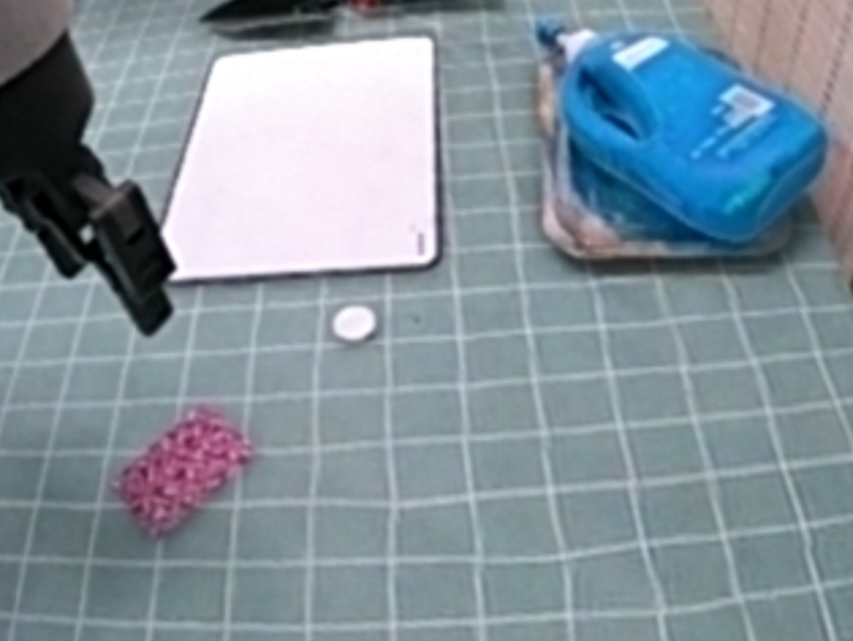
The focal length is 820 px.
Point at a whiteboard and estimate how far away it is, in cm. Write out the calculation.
Pixel: (283, 142)
Edge pixels: (177, 168), (440, 152)
Size in the image = sqrt((440 - 177)^2 + (168 - 152)^2) = 263 px
Real size: about 22.8 cm
Depth = focal length * real size / size in the image = 820 * 22.8 / 263 = 71.1 cm
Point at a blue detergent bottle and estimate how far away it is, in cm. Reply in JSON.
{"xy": [761, 150], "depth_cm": 53.2}
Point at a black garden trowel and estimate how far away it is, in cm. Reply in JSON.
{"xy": [316, 4], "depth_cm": 81.7}
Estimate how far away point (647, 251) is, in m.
0.56
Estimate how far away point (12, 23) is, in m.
0.27
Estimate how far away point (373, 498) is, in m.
0.47
